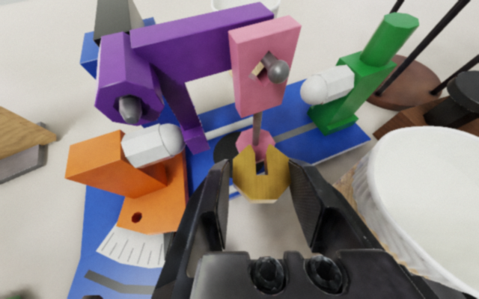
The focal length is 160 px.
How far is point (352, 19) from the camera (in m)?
0.295
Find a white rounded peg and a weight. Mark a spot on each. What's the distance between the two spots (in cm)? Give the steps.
White rounded peg: at (167, 142), depth ≈ 9.4 cm
Weight: at (248, 177), depth ≈ 9.5 cm
Offset across the image ≈ 5.3 cm
Depth offset = 9.5 − 9.4 = 0.1 cm
Distance = √(offset across the image² + depth offset²) = √(5.3² + 0.1²) = 5.3 cm
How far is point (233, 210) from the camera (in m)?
0.146
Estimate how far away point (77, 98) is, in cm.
23.0
